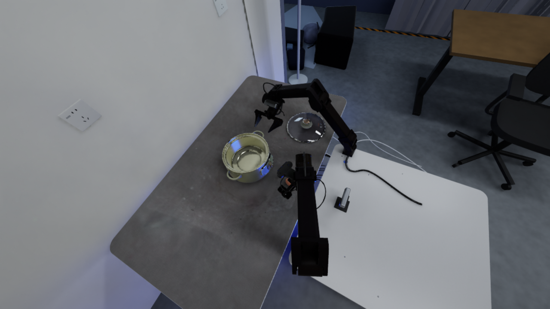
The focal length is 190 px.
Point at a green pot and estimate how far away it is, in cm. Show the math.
Location: (255, 159)
Edge pixels: (240, 134), (254, 181)
Size in the image = √((254 − 240)² + (181 − 134)²) = 49 px
Actual size ≈ 27.0 cm
Depth = focal length × actual size / size in the image = 190 × 27.0 / 49 = 104.7 cm
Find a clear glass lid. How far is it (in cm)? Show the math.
Location: (305, 125)
Edge pixels: (287, 127), (326, 127)
Size in the image = 326 − 287 = 39 px
Actual size ≈ 23.9 cm
Depth = focal length × actual size / size in the image = 190 × 23.9 / 39 = 116.4 cm
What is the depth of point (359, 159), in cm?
102.5
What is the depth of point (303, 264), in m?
0.451
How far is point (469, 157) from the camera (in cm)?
166.0
